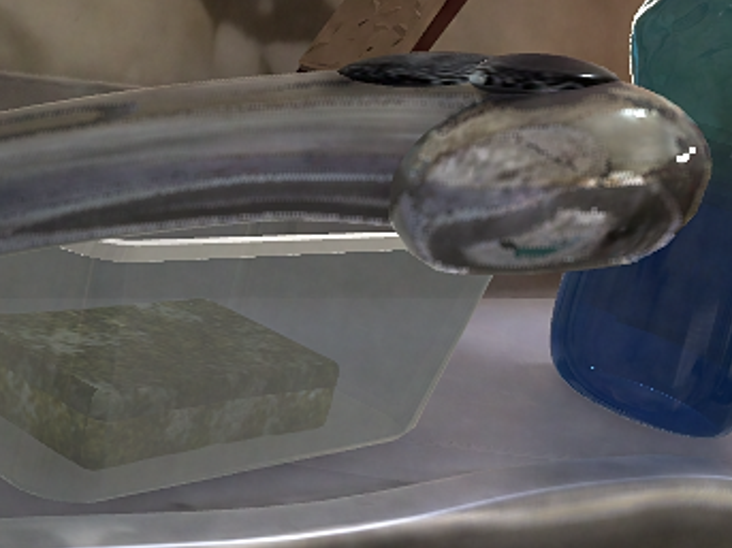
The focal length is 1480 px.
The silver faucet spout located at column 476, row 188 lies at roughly 22.9 centimeters from the camera.
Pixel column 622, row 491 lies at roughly 47.5 centimeters from the camera.
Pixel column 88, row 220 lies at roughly 27.2 centimeters from the camera.
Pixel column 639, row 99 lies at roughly 23.6 centimeters from the camera.
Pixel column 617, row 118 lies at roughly 23.0 centimeters from the camera.
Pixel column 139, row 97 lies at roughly 26.9 centimeters from the camera.
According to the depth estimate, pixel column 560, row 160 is 22.5 centimeters from the camera.
